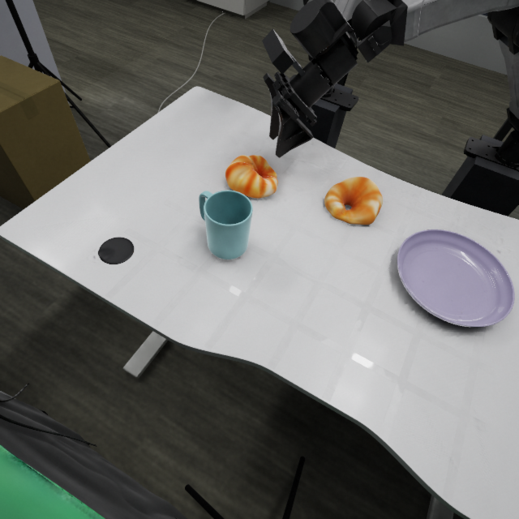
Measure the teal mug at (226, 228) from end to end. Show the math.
Physical size: about 11.5 cm
Edge pixels: (225, 190), (227, 259)
Size in pixels = sqrt((227 - 225)^2 + (259 - 190)^2) = 69 px
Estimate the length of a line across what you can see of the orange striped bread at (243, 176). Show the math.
Physical size: about 10.9 cm
Edge pixels: (225, 176), (277, 176)
Size in pixels = 277 - 225 = 52 px
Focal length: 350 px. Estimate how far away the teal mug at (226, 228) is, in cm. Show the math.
Depth = focal length * physical size / size in pixels = 350 * 11.5 / 69 = 58.3 cm
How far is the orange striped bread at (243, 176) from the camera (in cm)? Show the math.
Depth = focal length * physical size / size in pixels = 350 * 10.9 / 52 = 73.4 cm
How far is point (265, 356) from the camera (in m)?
0.519
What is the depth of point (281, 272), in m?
0.609
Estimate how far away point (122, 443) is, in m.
1.048
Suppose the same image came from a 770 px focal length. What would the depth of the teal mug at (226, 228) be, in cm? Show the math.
Depth = focal length * physical size / size in pixels = 770 * 11.5 / 69 = 128.3 cm
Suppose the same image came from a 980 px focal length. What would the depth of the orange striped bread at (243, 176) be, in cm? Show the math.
Depth = focal length * physical size / size in pixels = 980 * 10.9 / 52 = 205.4 cm
